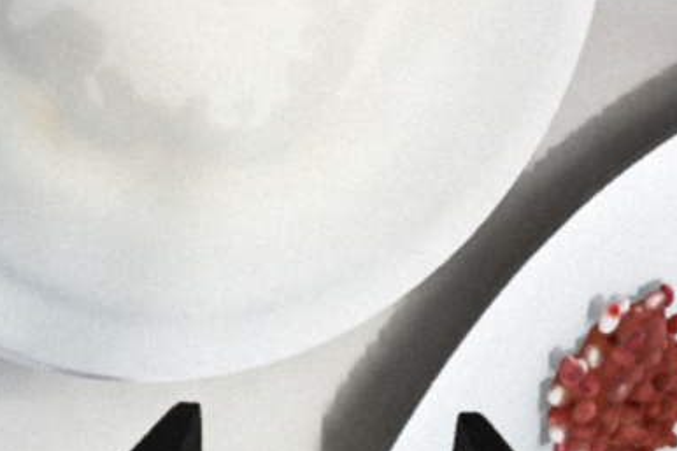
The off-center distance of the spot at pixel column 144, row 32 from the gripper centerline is 3.3 centimetres left.
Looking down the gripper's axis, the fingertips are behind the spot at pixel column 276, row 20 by 7.3 centimetres.
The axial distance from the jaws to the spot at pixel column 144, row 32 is 5.9 centimetres.
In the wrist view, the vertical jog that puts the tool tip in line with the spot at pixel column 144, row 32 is 3.7 centimetres up.
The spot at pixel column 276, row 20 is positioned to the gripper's left.
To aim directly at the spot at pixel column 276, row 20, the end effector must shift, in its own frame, up.
